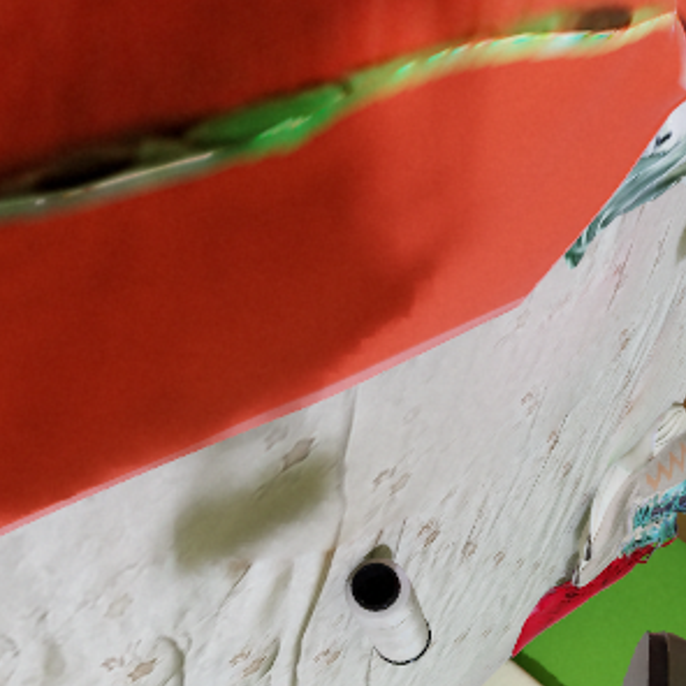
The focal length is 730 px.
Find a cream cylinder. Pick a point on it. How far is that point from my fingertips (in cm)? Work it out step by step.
Where the fingertips would meet: pixel (305, 646), depth ≈ 9.6 cm
Cream cylinder: pixel (388, 585), depth ≈ 43.0 cm
Forward = object depth - fingertip depth = 43.0 - 9.6 = 33.4 cm
Right of the fingertips ≈ 5.2 cm
Down from the fingertips ≈ 5.7 cm
Total distance = √(forward² + right² + down²) = √(33.4² + 5.2² + 5.7²) = 34.3 cm
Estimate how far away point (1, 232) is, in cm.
8.9
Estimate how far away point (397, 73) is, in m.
0.12
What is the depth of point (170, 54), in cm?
9.7
